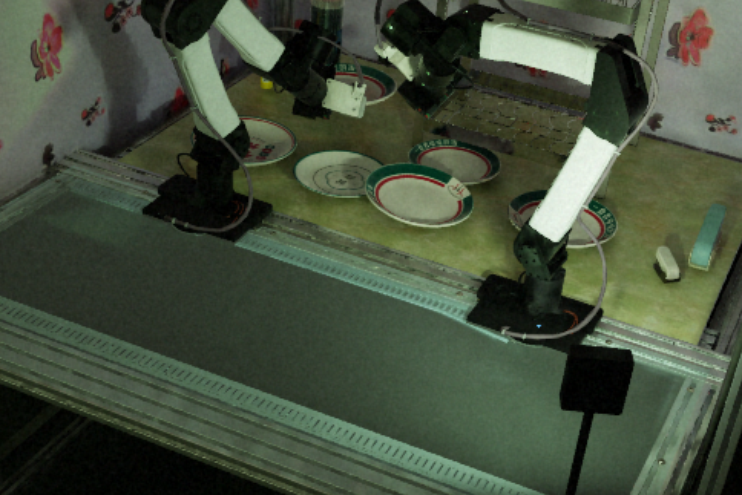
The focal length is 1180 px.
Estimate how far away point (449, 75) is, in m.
1.754
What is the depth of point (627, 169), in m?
2.362
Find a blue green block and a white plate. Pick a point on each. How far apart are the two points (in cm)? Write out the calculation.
Blue green block: pixel (707, 249), depth ~ 204.3 cm
White plate: pixel (437, 201), depth ~ 215.3 cm
Gap in the image plane ~ 47.7 cm
Depth gap = 215.3 - 204.3 = 11.0 cm
Straight-line distance = sqrt(gap in the image plane**2 + depth gap**2) = sqrt(47.7**2 + 11.0**2) = 49.0 cm
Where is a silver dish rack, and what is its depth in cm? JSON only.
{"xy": [465, 137], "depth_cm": 228.3}
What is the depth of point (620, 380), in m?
1.349
